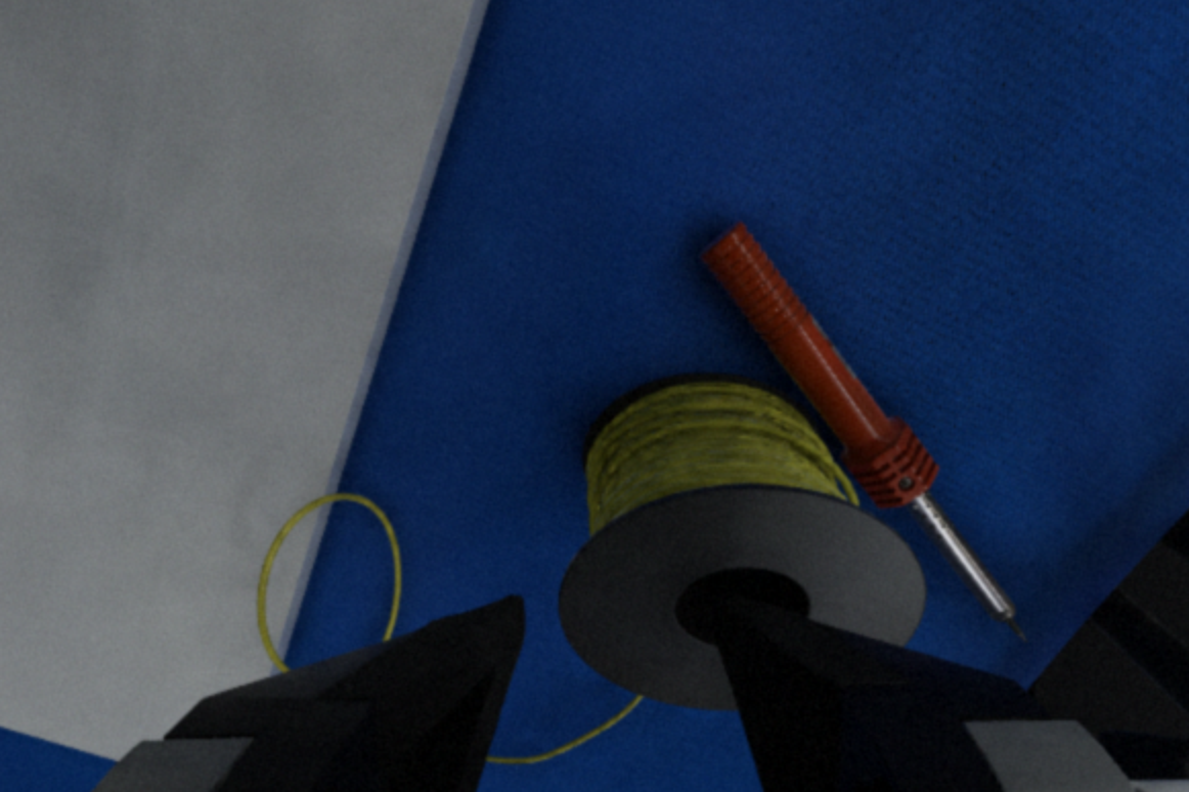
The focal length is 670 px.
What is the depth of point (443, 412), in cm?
24.5
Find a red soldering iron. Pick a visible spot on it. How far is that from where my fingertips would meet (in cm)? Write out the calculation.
Where the fingertips would meet: at (617, 607), depth ≈ 15.9 cm
Red soldering iron: at (860, 428), depth ≈ 22.6 cm
Ahead = object depth − fingertip depth = 22.6 − 15.9 = 6.7 cm
Right of the fingertips ≈ 8.1 cm
Down from the fingertips ≈ -4.8 cm
Total distance = √(ahead² + right² + down²) = √(6.7² + 8.1² + (-4.8)²) = 11.6 cm
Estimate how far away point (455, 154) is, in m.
0.21
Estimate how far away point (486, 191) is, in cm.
21.3
